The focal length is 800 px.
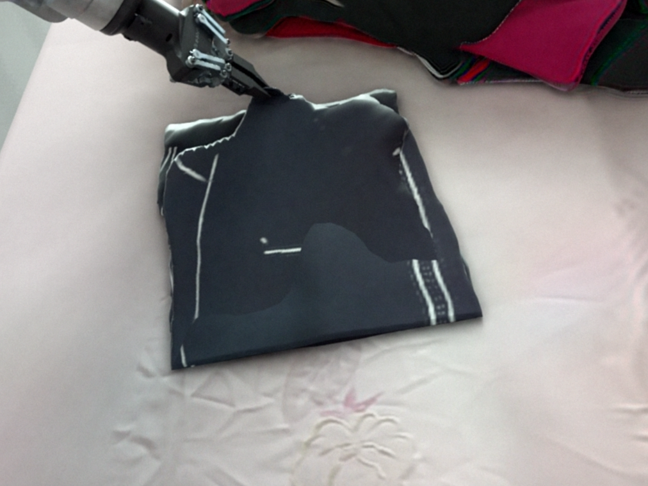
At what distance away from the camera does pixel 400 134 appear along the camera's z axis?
0.86m

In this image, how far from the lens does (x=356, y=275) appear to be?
76.4 centimetres

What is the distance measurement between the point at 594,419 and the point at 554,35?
0.43 m

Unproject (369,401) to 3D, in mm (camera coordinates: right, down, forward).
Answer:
(39, 138, 695)

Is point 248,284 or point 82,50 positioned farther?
point 82,50

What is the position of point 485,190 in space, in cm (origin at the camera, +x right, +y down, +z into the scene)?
(16.8, -5.4, 82.5)

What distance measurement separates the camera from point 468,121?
0.89 m

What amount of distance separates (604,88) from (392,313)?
38.2cm

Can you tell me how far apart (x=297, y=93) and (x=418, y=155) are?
7.19 inches

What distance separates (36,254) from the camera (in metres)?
0.85

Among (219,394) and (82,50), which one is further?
(82,50)

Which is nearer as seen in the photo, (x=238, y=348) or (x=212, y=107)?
(x=238, y=348)

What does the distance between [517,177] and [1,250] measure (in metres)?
0.56

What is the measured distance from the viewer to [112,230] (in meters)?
0.85

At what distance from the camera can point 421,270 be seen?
29.90 inches

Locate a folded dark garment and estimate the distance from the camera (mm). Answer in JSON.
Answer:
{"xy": [244, 267], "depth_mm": 786}

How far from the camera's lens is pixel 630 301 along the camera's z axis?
735 millimetres

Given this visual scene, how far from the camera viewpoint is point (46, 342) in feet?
2.54
